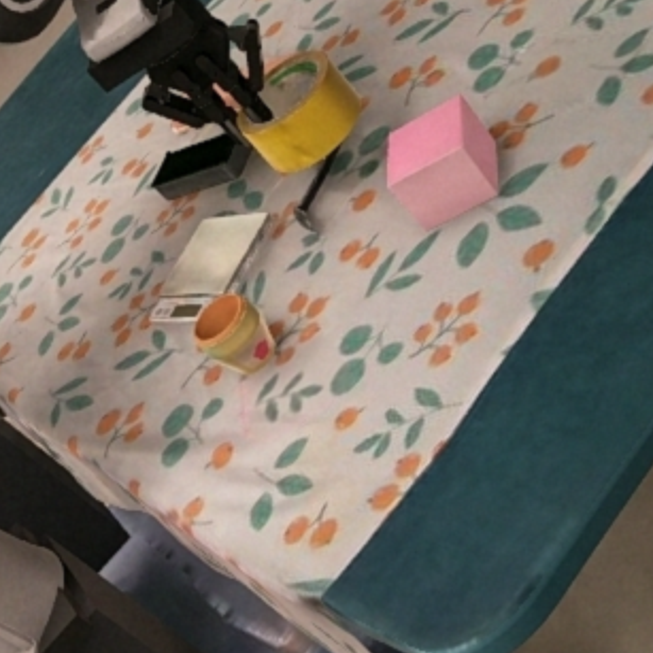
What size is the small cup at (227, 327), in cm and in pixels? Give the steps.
True span ~ 7.2 cm
Edge pixels: (206, 306), (265, 365)
Span in the image = sqrt((265 - 206)**2 + (365 - 306)**2) = 83 px
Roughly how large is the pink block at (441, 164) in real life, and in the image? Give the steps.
True span ~ 8.9 cm
Edge pixels: (415, 119), (467, 210)
Span in the image = sqrt((467 - 415)**2 + (210 - 119)**2) = 105 px
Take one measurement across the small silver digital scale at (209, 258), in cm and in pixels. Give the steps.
True span ~ 12.6 cm
Edge pixels: (179, 325), (245, 215)
Span in the image = sqrt((245 - 179)**2 + (325 - 215)**2) = 128 px
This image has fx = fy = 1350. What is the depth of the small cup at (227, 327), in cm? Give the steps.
Distance = focal length * true span / span in the image = 1350 * 7.2 / 83 = 117.1 cm
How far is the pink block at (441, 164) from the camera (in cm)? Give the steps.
Distance = focal length * true span / span in the image = 1350 * 8.9 / 105 = 114.4 cm
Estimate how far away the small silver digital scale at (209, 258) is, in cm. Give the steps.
Distance = focal length * true span / span in the image = 1350 * 12.6 / 128 = 132.9 cm
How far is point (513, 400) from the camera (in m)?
0.932
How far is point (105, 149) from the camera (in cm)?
165.8
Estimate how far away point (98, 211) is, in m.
1.557
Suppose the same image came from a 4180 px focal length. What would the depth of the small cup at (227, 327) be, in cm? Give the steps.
Distance = focal length * true span / span in the image = 4180 * 7.2 / 83 = 362.6 cm
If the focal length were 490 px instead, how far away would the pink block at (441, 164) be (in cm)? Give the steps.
Distance = focal length * true span / span in the image = 490 * 8.9 / 105 = 41.5 cm
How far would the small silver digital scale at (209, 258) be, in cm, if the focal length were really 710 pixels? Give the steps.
Distance = focal length * true span / span in the image = 710 * 12.6 / 128 = 69.9 cm
